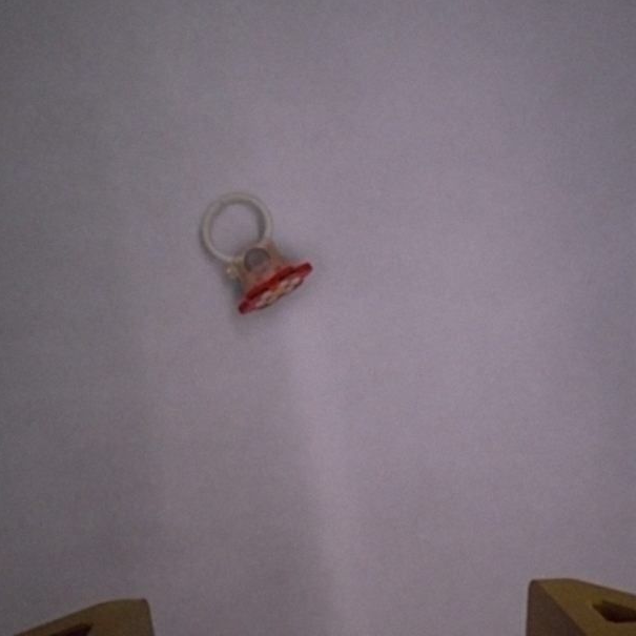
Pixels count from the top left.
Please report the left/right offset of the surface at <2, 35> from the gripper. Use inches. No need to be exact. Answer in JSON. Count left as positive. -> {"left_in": 4}
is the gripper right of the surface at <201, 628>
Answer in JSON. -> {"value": true}
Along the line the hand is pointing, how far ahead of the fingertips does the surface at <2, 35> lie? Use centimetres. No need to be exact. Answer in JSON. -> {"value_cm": 15}
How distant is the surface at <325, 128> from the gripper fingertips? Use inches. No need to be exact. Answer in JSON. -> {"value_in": 6}
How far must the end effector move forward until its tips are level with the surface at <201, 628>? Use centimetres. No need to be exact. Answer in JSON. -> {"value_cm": 9}
